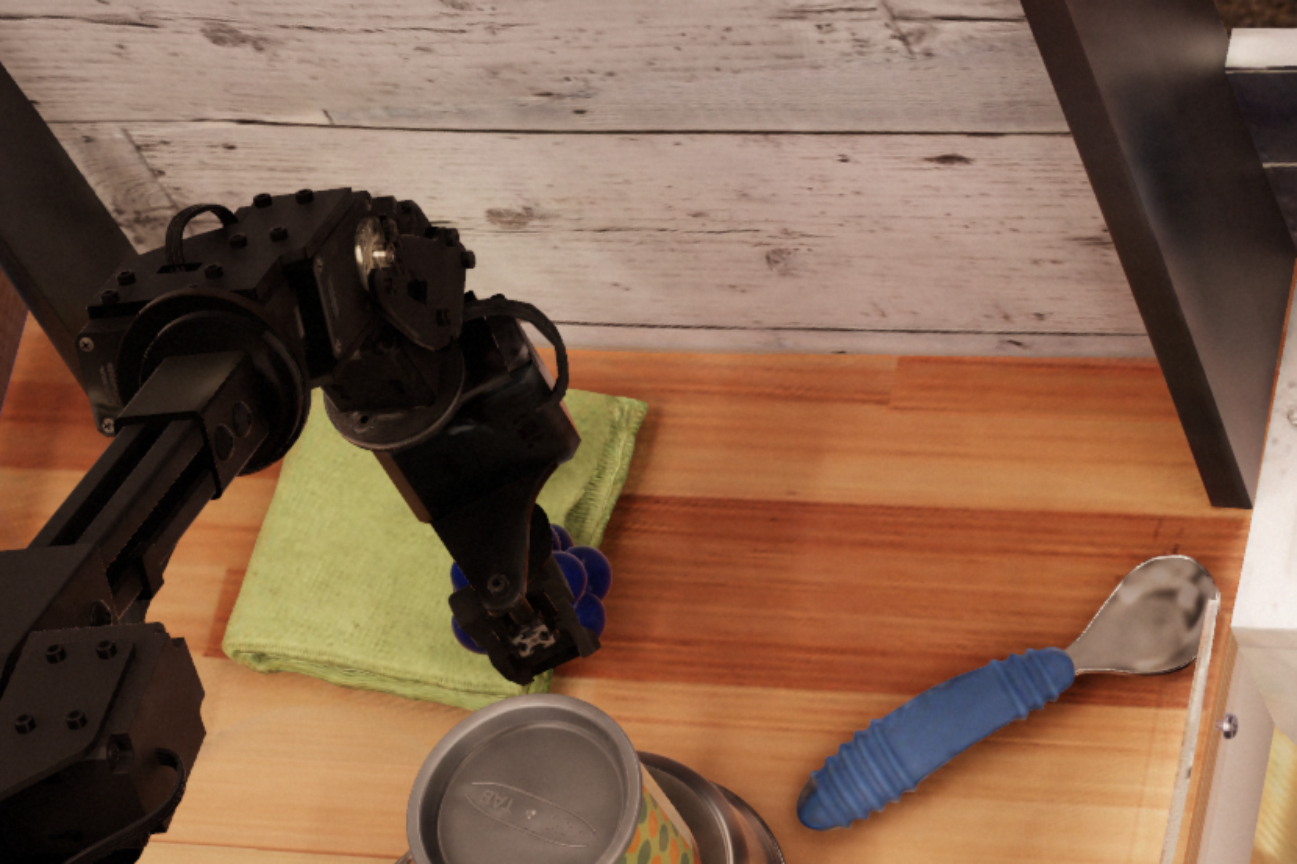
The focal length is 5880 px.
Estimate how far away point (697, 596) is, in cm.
166.6
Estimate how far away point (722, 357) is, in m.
1.699
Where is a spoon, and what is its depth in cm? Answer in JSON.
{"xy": [925, 731], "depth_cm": 160.3}
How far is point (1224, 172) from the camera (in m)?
1.577
